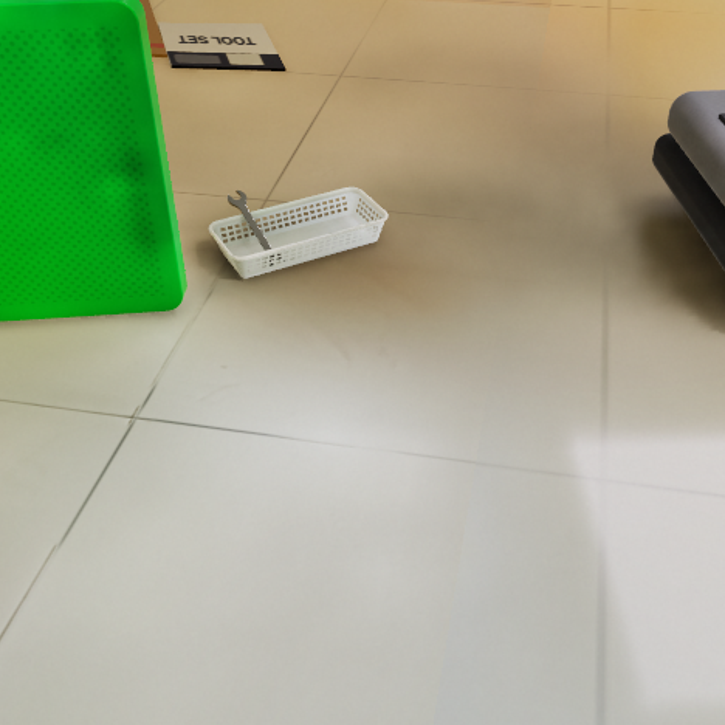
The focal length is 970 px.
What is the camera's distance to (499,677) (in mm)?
957

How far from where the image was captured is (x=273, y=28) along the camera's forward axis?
2.450 metres

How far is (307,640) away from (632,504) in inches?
16.38

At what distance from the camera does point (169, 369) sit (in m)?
1.350

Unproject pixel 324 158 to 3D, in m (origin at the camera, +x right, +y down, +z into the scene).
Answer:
(-0.073, -0.394, 1.861)

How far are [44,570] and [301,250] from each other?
0.664m

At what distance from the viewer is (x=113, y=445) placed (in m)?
1.229

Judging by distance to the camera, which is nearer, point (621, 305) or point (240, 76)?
point (621, 305)

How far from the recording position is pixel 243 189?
1.765 m

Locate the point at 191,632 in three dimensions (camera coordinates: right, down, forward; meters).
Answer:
(-0.176, 0.278, 1.005)

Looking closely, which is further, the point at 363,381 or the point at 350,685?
the point at 363,381

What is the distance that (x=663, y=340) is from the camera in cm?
138.8

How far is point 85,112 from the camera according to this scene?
4.039 ft

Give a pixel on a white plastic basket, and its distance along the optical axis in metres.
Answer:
(327,243), 1.607 metres

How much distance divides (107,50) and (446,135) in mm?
901

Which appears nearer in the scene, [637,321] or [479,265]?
[637,321]

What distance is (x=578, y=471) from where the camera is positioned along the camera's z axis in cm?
118.0
